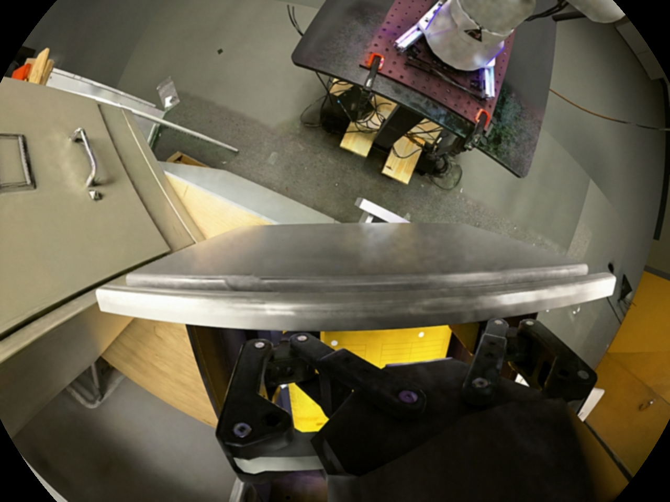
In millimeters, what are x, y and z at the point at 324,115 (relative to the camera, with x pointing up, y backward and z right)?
(702, -1209, -53)

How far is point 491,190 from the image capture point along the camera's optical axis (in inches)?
50.64

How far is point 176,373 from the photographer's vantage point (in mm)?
538

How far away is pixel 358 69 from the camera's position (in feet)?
1.44

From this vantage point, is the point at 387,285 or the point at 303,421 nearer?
the point at 387,285

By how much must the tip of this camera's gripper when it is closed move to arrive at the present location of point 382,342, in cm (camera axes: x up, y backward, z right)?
(-8.4, -15.8, 2.9)

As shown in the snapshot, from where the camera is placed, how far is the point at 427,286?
149 mm

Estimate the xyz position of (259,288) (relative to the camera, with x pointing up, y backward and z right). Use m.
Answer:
(-0.022, -0.150, -0.045)

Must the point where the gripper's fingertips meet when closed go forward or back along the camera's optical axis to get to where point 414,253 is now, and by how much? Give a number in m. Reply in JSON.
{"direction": "forward", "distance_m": 0.032}

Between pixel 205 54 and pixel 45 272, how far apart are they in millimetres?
1634

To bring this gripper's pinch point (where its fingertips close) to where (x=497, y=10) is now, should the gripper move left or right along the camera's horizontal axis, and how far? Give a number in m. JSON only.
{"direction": "right", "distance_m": 0.202}

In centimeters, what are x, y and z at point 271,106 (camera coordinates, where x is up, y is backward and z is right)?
(76.8, -119.5, -33.7)

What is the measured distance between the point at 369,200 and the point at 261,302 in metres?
1.25

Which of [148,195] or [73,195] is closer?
[73,195]

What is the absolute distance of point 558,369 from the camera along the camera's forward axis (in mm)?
67

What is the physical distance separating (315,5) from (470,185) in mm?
1421

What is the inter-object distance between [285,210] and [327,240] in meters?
0.57

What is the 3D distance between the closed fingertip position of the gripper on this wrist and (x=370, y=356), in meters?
0.19

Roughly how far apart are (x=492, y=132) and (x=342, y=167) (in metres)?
0.89

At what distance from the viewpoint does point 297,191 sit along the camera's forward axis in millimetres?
1300

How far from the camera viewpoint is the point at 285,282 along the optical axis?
0.15m

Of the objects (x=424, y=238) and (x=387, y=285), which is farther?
(x=424, y=238)

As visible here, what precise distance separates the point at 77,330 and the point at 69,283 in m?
0.09

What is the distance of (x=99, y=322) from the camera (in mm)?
247

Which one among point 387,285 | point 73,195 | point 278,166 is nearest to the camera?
point 387,285

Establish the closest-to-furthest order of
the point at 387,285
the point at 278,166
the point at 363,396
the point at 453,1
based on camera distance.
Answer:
1. the point at 363,396
2. the point at 387,285
3. the point at 453,1
4. the point at 278,166

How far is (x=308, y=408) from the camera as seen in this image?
0.35m
